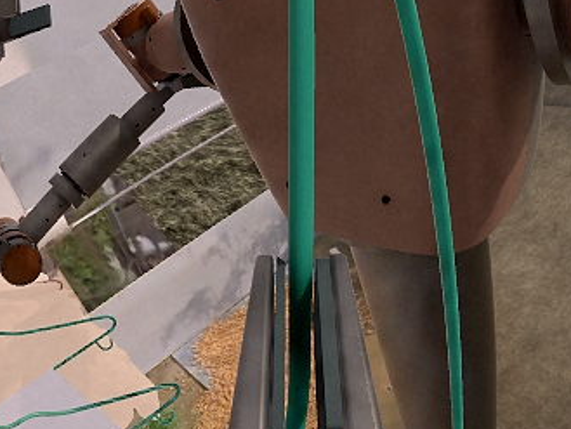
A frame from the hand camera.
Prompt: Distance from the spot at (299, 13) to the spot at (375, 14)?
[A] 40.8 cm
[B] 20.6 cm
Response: B

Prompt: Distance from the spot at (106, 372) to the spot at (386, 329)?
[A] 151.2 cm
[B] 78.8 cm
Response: B

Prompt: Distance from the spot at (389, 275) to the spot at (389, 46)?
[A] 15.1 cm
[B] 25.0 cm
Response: B

